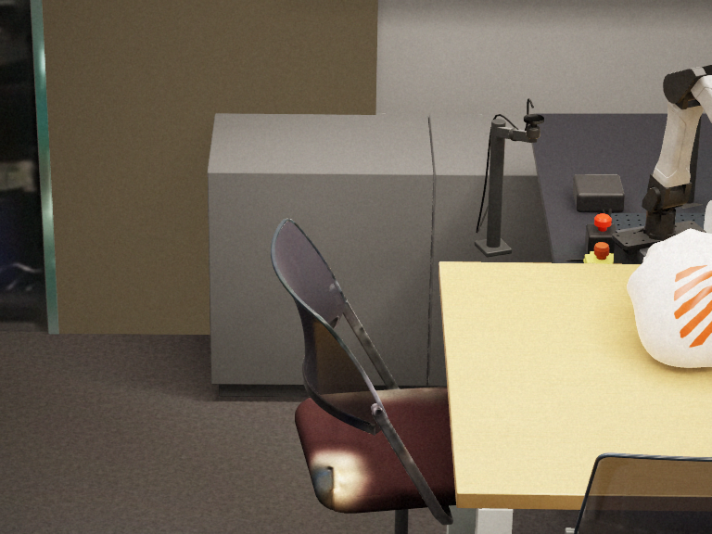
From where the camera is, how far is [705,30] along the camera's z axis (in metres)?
6.159

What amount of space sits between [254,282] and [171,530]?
0.769 meters

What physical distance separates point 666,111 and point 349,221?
994mm

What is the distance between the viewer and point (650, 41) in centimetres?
617.2

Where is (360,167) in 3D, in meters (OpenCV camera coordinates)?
(0.011, -0.264, 5.919)

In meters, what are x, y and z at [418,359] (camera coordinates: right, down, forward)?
(0.172, 0.253, 6.130)

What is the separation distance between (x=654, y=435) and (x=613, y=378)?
217 millimetres

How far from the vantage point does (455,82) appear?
6221 mm

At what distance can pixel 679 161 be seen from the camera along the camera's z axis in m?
4.688

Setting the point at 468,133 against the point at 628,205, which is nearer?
the point at 628,205

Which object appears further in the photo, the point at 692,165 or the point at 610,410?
the point at 692,165

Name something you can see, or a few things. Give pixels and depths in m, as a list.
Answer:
- chair (351, 466): 4.395 m

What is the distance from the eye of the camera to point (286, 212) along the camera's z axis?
593.2 cm

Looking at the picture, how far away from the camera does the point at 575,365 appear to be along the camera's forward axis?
4311mm

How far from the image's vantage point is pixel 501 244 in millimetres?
5089

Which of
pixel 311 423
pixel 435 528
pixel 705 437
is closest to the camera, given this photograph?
pixel 705 437

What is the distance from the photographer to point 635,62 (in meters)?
6.199

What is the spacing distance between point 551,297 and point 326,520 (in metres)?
1.322
